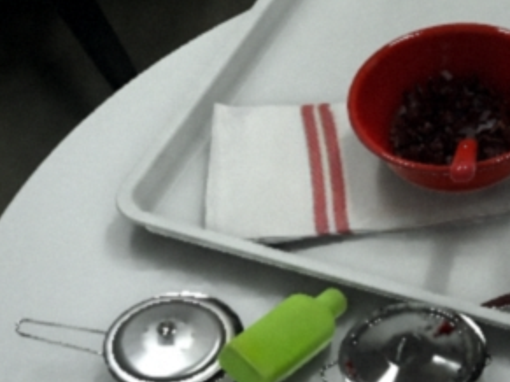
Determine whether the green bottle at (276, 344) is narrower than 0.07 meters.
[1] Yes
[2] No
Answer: [1]
